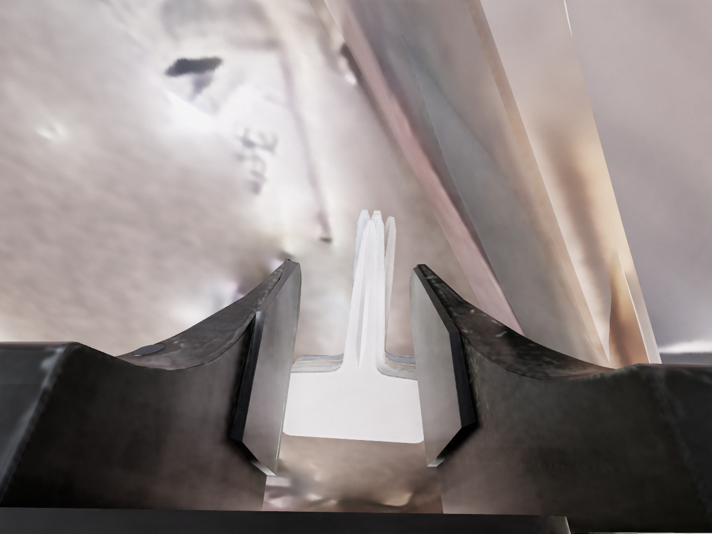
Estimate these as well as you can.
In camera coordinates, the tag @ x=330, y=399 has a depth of 0.17 m.
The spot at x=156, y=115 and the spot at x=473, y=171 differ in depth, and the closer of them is the spot at x=473, y=171.
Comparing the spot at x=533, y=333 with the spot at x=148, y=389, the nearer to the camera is the spot at x=148, y=389.
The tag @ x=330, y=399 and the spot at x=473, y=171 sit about 0.12 m from each other.
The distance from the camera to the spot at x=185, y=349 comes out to 0.08 m.
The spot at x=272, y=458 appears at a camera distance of 0.11 m.
